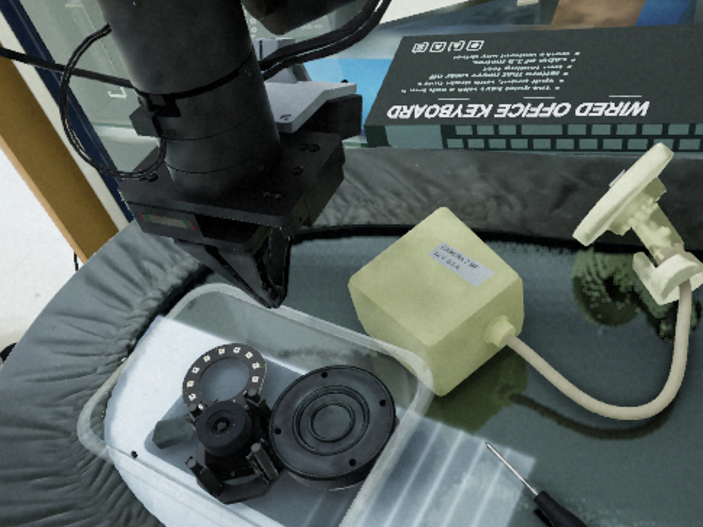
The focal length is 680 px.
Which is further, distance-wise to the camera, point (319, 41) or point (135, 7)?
point (319, 41)

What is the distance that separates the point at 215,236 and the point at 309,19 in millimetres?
111

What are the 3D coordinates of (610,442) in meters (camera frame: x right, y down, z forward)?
(0.135, 0.093, 0.359)

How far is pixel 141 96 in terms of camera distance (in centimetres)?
29.2

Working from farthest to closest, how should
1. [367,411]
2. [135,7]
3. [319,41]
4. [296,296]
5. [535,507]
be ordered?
1. [296,296]
2. [367,411]
3. [535,507]
4. [319,41]
5. [135,7]

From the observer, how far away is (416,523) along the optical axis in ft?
1.147

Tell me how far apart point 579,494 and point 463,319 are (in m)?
0.104

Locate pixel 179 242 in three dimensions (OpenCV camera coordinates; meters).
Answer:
(-0.089, -0.011, 0.348)

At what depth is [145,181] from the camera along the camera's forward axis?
34.1 cm

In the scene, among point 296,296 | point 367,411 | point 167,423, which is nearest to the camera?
point 367,411

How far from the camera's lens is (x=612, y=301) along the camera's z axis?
0.421 metres

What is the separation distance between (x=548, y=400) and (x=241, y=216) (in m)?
0.201

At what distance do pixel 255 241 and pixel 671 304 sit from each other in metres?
0.251

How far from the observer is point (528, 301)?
0.434m

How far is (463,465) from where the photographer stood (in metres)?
0.367

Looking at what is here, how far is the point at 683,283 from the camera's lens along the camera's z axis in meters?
0.395

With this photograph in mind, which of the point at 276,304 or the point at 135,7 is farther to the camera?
the point at 276,304

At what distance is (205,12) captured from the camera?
26.6 cm

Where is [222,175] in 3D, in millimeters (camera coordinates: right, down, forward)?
(-60, -40, 312)

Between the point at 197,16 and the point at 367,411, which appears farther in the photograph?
the point at 367,411

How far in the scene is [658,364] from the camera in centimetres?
38.5

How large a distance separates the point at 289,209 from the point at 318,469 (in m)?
0.143

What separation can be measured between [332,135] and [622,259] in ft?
0.710
